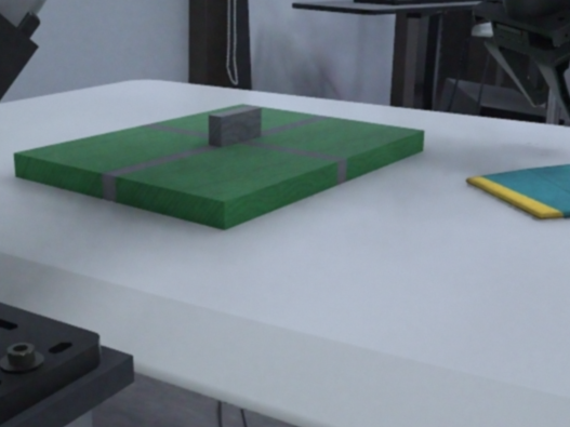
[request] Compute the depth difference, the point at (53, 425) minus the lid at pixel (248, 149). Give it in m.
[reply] -0.381 meters.
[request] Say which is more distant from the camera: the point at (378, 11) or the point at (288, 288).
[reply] The point at (378, 11).
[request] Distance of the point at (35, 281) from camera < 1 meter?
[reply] Yes.
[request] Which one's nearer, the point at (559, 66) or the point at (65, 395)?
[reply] The point at (65, 395).
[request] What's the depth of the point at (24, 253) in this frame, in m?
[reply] 0.496 meters.
